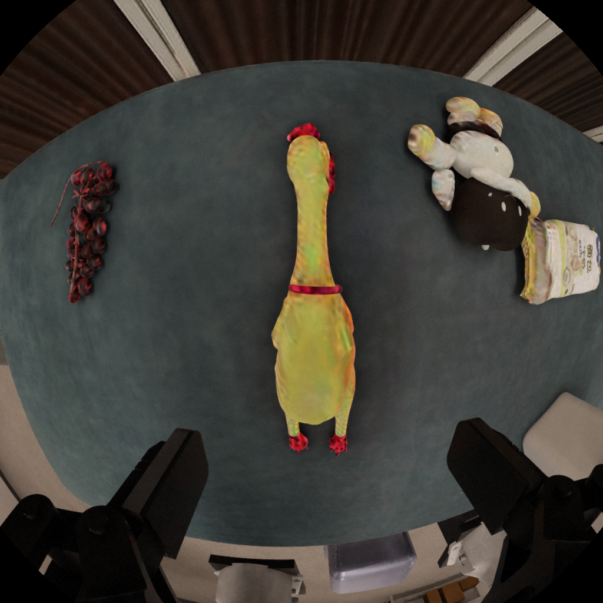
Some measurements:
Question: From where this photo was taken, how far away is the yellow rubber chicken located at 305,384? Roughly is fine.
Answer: 7 inches

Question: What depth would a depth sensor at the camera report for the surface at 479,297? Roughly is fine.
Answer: 9 inches

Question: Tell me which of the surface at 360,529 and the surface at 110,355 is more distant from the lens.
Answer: The surface at 360,529

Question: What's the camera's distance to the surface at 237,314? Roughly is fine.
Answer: 10 inches

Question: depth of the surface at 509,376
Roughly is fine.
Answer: 10 inches

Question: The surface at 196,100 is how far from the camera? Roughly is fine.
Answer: 8 inches

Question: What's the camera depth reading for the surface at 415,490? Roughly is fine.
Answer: 11 inches

